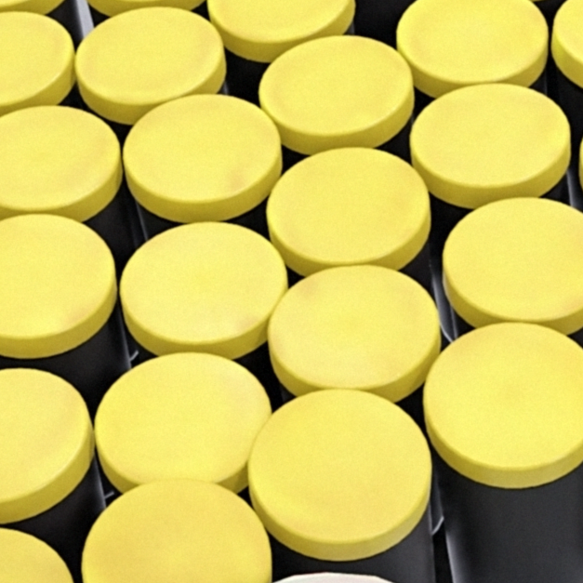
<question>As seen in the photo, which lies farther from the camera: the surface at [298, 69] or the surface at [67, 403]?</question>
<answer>That would be the surface at [298, 69].</answer>
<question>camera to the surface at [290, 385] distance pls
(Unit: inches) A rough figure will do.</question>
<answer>Depth: 14 in.</answer>
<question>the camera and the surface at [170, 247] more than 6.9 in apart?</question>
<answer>yes</answer>
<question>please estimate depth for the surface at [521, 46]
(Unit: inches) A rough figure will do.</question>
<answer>I'd say 16 in.</answer>
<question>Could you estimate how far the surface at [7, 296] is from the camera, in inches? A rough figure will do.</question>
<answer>Looks like 15 in.</answer>
